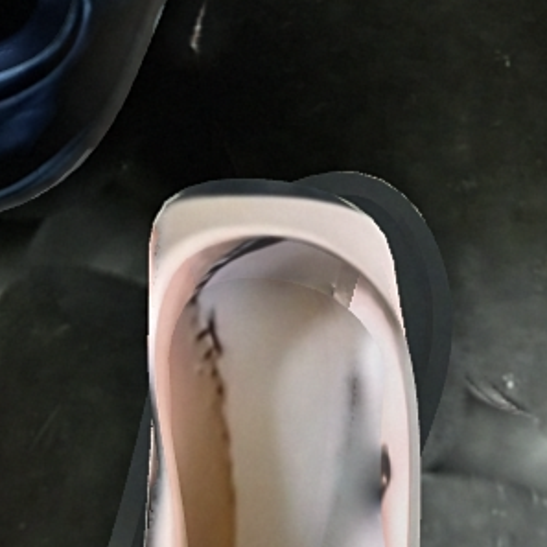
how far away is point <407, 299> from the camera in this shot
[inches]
About 8.8 in.
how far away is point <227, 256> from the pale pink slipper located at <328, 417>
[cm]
About 6.0 cm.
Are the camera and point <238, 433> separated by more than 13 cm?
Yes.
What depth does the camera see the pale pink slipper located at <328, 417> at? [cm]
About 19.7 cm.
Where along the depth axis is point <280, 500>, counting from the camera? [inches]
About 7.4 in.
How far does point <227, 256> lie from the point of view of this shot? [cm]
About 19.7 cm.
